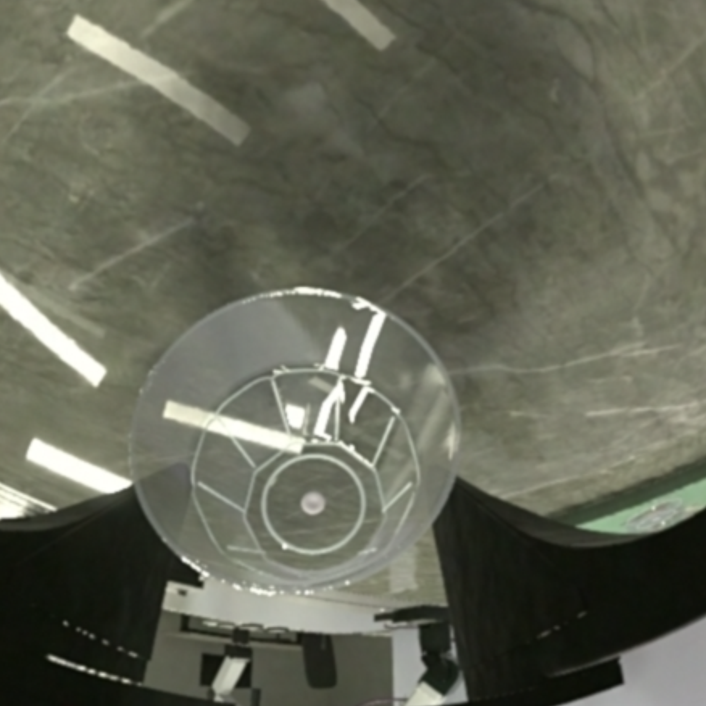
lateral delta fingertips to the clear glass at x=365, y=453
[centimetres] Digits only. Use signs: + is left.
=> -2.4
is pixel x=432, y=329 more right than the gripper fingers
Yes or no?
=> Yes.
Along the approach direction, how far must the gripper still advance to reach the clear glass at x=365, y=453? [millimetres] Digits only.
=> 23
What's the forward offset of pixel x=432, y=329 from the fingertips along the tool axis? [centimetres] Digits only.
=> 2.8
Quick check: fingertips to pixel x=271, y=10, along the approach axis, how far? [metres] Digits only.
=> 0.017
